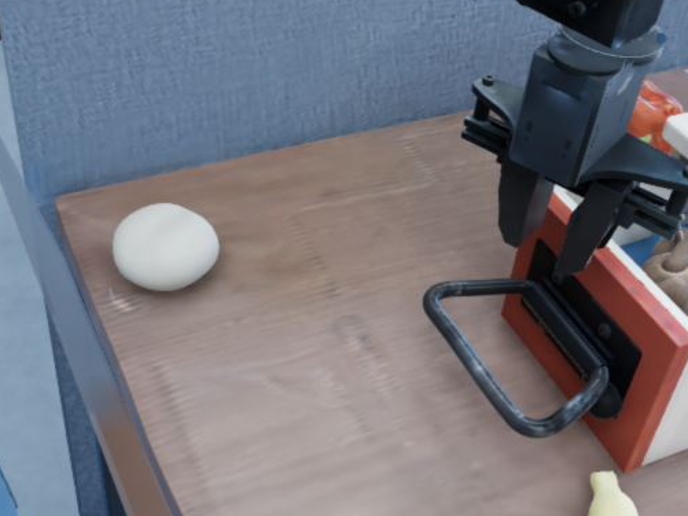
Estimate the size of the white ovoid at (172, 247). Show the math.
Physical size ~ 5.5 cm
Edges: (112, 247), (218, 247)
Size in pixels = 218 - 112 = 106 px
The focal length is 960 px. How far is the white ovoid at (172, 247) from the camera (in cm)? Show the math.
Depth = focal length * physical size / size in pixels = 960 * 5.5 / 106 = 49.8 cm
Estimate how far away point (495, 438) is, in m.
0.462
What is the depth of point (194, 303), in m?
0.514
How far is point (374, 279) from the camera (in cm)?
54.3
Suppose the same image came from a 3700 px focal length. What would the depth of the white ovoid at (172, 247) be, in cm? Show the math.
Depth = focal length * physical size / size in pixels = 3700 * 5.5 / 106 = 192.0 cm
